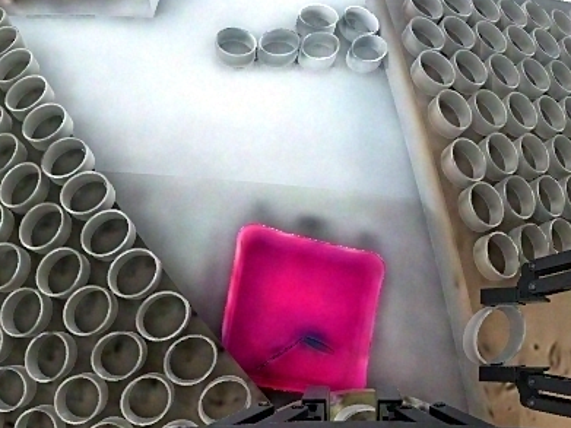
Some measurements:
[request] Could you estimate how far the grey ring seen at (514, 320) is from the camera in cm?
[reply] 22.1 cm
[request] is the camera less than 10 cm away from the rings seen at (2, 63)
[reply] No
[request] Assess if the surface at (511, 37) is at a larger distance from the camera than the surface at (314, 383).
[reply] Yes
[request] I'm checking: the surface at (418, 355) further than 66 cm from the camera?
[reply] No
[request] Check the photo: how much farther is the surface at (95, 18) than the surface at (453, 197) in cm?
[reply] 4.9 cm
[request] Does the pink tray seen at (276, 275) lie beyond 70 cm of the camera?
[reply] No
